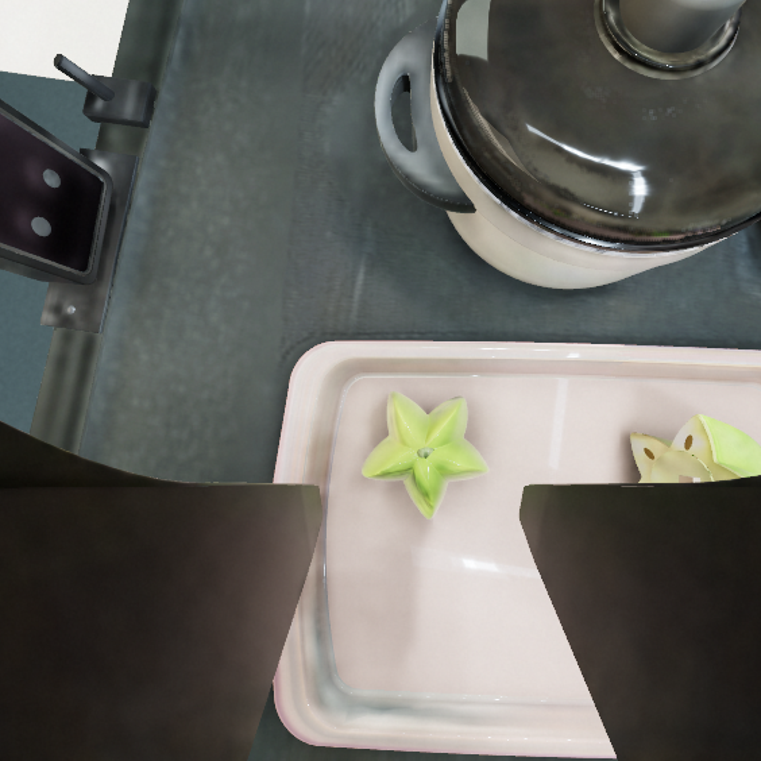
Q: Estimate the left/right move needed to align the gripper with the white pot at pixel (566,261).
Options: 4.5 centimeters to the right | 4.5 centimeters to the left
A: 4.5 centimeters to the right
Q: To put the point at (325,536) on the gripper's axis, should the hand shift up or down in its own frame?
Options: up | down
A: down
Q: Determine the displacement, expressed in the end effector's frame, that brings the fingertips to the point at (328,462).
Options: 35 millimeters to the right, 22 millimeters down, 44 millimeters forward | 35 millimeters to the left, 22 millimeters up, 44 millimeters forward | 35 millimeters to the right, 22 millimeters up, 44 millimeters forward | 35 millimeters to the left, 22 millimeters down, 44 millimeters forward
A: 35 millimeters to the left, 22 millimeters down, 44 millimeters forward
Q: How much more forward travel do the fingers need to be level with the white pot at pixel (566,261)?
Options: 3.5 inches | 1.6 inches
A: 1.6 inches
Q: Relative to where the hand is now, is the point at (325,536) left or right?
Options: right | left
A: left
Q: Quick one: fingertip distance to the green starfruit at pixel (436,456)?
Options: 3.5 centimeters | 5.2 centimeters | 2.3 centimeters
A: 2.3 centimeters
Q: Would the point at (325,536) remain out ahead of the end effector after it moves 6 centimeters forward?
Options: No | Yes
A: No
